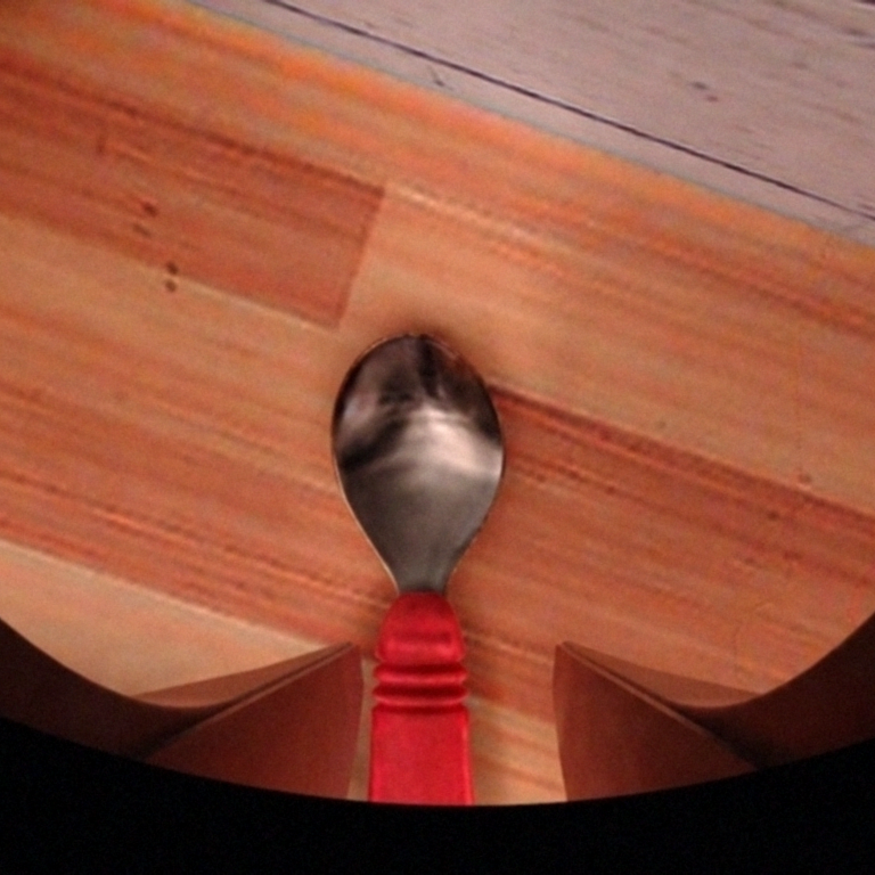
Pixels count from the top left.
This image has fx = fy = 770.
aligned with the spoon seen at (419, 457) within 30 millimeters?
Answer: yes
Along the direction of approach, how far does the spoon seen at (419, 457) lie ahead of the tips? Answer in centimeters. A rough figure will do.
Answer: 4 centimeters
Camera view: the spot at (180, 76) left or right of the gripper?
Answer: left
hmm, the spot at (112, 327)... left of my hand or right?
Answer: left
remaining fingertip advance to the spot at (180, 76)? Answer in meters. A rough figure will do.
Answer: 0.07 meters
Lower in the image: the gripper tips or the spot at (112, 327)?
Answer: the gripper tips
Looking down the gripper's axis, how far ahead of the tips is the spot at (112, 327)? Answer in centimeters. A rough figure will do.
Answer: 5 centimeters
